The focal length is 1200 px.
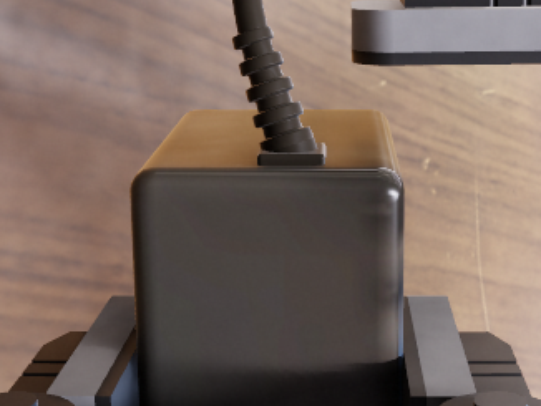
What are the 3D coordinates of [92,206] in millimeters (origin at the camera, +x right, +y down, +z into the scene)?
(-43, 1, 297)

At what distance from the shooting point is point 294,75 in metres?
0.34

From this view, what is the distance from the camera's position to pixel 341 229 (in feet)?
0.41

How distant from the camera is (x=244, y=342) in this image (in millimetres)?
129

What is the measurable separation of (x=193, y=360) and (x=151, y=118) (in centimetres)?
18.1

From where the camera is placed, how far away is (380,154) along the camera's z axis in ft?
0.44

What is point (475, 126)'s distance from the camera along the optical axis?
1.285ft

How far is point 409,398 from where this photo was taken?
4.75 inches

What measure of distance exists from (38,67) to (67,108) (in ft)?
0.04

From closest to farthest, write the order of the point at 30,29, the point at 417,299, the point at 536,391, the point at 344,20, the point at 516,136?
the point at 417,299, the point at 30,29, the point at 344,20, the point at 516,136, the point at 536,391

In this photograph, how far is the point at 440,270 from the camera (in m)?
0.39

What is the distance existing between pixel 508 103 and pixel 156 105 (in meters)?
0.14

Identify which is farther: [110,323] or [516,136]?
[516,136]

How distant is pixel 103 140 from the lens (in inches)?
11.67

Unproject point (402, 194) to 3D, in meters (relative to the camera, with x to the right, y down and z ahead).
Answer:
(0.014, -0.001, 0.126)

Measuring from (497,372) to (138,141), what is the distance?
182 millimetres

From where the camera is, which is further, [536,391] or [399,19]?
[536,391]
